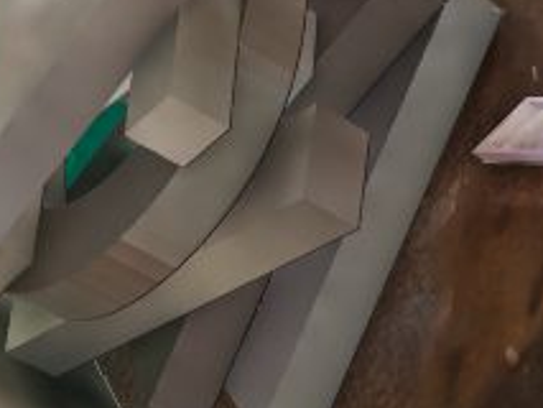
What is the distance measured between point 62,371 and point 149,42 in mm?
329

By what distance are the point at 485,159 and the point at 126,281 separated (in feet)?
0.885

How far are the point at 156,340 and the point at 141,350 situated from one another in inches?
0.70

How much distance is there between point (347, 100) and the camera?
1809 millimetres

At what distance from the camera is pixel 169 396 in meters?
1.769

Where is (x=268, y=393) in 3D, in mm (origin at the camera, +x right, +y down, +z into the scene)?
(-2, 135, 1744)

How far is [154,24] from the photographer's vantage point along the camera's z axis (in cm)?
164.3

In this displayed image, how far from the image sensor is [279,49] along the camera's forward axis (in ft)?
5.545

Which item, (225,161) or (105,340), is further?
(105,340)

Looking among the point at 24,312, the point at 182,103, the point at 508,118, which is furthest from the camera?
the point at 24,312

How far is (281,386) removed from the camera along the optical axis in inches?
68.53

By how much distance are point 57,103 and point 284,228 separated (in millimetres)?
175

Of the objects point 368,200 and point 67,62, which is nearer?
point 67,62

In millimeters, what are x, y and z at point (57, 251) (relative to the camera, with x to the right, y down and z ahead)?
(-152, 34, 1740)

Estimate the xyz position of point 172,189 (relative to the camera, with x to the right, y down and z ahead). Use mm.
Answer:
(-67, -10, 1663)

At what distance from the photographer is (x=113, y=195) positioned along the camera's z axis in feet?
5.614

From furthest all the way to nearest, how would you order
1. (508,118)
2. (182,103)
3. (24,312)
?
(24,312)
(508,118)
(182,103)

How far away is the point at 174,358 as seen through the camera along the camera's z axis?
1.768 meters

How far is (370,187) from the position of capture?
176.4 centimetres

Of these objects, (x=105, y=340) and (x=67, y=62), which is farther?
(x=105, y=340)

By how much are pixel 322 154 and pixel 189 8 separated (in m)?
0.132

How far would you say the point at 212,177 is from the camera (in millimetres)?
1669

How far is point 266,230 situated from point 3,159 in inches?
7.29
